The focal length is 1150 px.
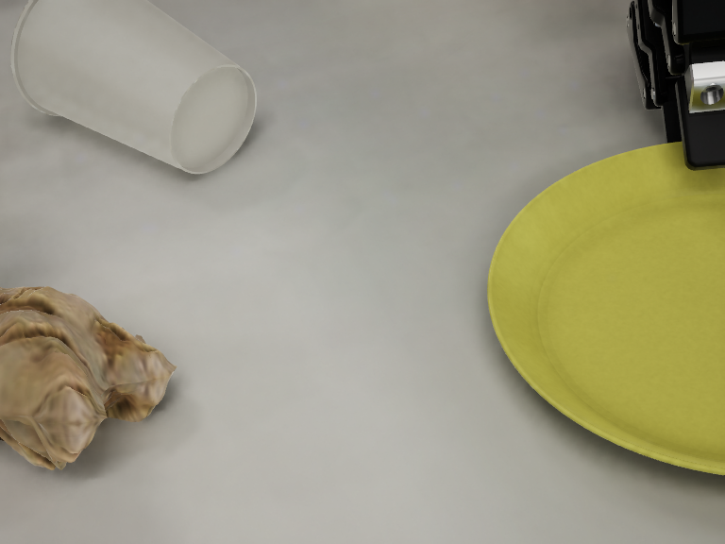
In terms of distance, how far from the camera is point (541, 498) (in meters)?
0.378

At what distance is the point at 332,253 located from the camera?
0.491 m

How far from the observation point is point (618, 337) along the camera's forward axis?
424mm

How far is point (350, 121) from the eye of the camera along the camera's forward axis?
1.872ft

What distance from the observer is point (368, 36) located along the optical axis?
636 mm

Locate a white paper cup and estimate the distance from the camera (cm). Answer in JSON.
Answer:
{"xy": [142, 80], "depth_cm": 51.9}

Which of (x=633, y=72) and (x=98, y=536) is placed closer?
(x=98, y=536)

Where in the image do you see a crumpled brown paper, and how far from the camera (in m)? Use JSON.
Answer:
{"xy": [57, 341], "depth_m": 0.388}

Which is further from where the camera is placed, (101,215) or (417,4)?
(417,4)

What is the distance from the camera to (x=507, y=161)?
1.731 feet

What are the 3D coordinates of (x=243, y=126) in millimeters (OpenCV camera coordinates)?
(-58, -71, 558)

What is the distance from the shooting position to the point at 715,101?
0.457m

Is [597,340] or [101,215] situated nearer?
[597,340]

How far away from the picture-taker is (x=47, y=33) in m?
0.544

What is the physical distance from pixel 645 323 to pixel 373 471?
0.117 metres

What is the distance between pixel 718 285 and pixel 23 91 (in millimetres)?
342

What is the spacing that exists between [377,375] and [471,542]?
0.084 m

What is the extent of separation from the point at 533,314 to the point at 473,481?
7.8cm

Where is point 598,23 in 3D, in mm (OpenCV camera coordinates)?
(126, -133, 617)
